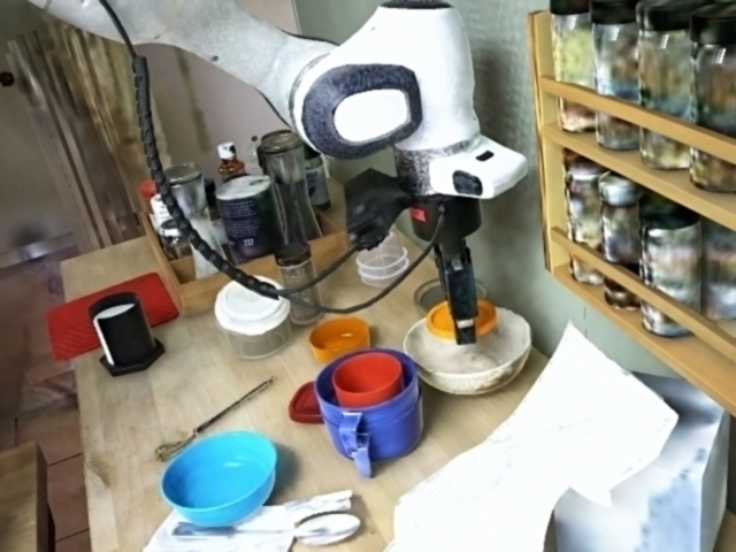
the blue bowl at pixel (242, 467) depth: 856 mm
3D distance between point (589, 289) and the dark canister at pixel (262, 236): 639 mm
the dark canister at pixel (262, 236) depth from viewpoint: 1195 mm
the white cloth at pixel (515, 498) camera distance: 573 mm
